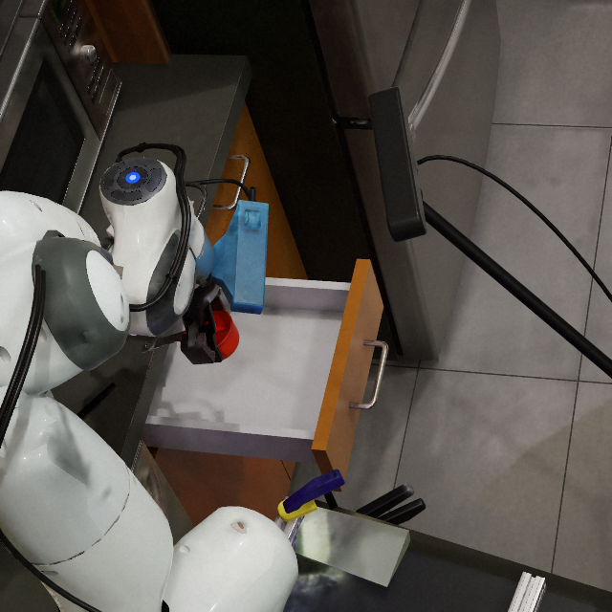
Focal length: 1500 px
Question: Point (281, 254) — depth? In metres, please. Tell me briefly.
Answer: Around 2.49 metres.

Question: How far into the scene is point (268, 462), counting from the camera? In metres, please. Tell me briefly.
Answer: Maybe 2.50 metres.

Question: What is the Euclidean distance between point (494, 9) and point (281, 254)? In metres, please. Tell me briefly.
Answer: Around 0.93 metres, point to point.

